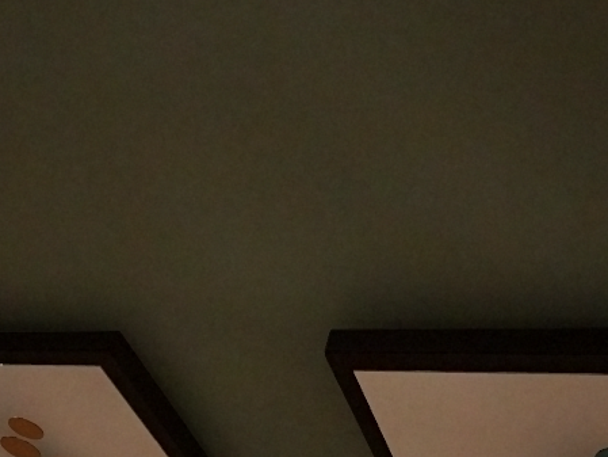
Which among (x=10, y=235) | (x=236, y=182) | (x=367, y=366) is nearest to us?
(x=236, y=182)

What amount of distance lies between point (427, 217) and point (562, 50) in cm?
15.6

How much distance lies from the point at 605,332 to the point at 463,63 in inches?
9.04

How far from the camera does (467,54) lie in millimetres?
515

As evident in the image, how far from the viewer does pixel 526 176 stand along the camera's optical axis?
0.57m

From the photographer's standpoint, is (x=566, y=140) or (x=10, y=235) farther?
(x=10, y=235)

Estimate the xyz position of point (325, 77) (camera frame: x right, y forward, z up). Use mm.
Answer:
(13, 551, 91)

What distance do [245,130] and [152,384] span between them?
333 millimetres

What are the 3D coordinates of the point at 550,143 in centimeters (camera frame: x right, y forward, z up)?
(14.5, 54.4, 5.0)

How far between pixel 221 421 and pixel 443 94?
0.47 meters

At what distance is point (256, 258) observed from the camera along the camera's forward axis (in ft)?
2.26

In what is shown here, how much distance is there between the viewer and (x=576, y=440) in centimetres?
69.1

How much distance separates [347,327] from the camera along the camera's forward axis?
0.72 metres

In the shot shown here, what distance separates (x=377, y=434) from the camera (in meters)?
0.76

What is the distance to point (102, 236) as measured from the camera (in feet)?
2.36

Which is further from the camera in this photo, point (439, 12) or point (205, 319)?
point (205, 319)

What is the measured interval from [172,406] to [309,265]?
289 millimetres

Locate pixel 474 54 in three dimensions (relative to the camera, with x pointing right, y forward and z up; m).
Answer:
(0.095, 0.514, 0.097)

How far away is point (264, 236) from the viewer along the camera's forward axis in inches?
26.36

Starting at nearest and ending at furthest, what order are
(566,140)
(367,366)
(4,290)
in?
(566,140) → (367,366) → (4,290)

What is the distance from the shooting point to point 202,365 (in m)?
0.82

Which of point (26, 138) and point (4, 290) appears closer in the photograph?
point (26, 138)

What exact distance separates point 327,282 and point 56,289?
25.9 centimetres
